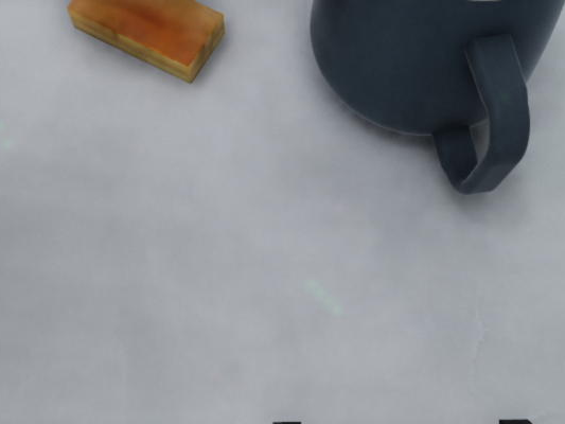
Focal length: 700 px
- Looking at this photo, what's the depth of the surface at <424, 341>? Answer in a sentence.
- The surface at <424, 341> is at a depth of 258 millimeters.
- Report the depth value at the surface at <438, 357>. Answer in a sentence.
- From where the picture was taken, the surface at <438, 357> is about 257 millimeters away.
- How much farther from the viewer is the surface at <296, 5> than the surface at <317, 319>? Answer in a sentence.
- The surface at <296, 5> is more remote from the camera than the surface at <317, 319> by 48 millimeters.
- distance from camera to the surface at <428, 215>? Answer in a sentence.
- From the viewpoint of this photo, the surface at <428, 215> is 276 millimeters away.
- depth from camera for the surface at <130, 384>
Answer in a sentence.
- In this image, the depth of the surface at <130, 384> is roughly 250 millimeters.
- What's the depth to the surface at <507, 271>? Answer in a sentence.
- In camera coordinates, the surface at <507, 271> has a depth of 269 millimeters.
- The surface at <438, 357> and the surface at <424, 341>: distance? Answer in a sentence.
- The real-world distance between the surface at <438, 357> and the surface at <424, 341> is approximately 7 millimeters.
